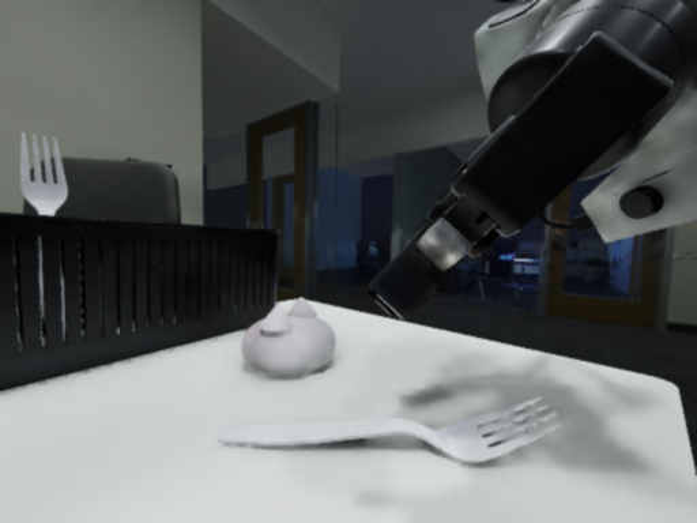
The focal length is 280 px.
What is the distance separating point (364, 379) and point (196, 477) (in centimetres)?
11.5

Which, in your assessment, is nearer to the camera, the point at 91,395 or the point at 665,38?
the point at 665,38

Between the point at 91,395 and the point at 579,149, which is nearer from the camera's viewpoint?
the point at 579,149

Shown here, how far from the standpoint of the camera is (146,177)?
898 mm

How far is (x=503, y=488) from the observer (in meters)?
0.12

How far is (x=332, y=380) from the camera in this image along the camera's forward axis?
20.2cm

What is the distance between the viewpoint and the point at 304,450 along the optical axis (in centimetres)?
13.4

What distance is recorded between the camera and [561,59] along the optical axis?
12.2 cm

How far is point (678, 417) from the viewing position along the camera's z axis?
167 millimetres

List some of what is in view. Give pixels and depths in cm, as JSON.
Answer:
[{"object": "black cutlery box", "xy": [187, 279], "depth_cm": 25.9}, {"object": "fork", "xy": [467, 441], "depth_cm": 13.6}]

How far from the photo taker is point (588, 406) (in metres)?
0.18

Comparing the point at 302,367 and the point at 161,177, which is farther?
the point at 161,177

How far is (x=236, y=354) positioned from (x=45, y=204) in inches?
7.54

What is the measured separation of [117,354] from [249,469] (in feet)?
0.56

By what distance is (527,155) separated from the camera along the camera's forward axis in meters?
0.09

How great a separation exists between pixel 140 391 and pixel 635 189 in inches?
13.07

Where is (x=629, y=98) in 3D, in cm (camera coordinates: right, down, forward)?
(8.0, -4.6, 8.0)

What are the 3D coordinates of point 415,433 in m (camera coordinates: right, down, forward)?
(0.032, 0.081, 0.133)
